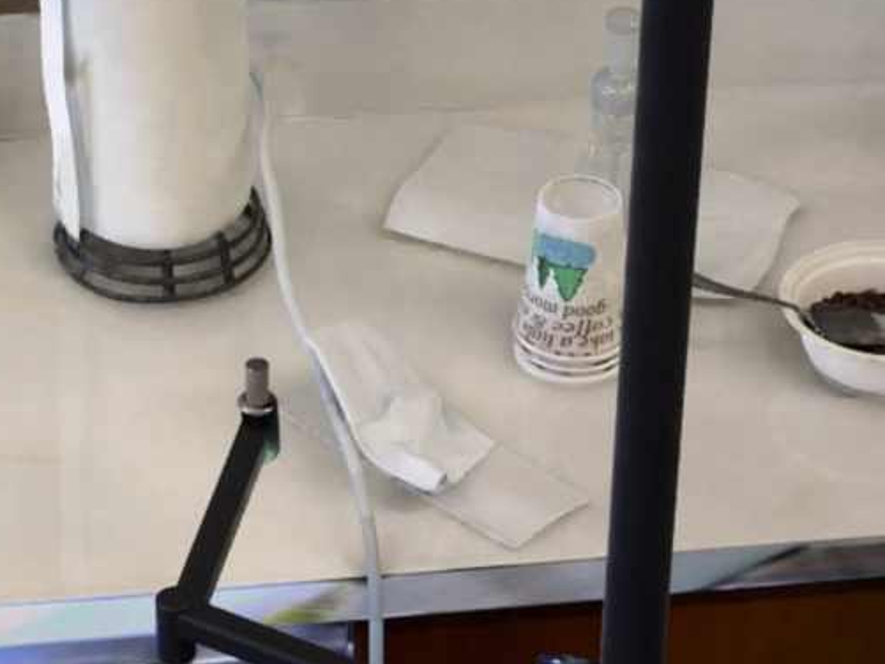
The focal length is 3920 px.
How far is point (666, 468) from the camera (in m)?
2.049
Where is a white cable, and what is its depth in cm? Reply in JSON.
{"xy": [350, 461], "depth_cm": 271.8}
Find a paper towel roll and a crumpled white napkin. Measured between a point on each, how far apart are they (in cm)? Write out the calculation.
Paper towel roll: at (179, 154), depth ~ 289.3 cm
Crumpled white napkin: at (393, 419), depth ~ 275.9 cm
Gap across the image ~ 25.2 cm
Depth gap = 289.3 - 275.9 = 13.4 cm
Distance = sqrt(gap across the image**2 + depth gap**2) = sqrt(25.2**2 + 13.4**2) = 28.5 cm
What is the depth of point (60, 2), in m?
2.832
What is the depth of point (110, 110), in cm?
287.6
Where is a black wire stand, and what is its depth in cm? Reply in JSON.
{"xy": [166, 283], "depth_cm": 294.2}
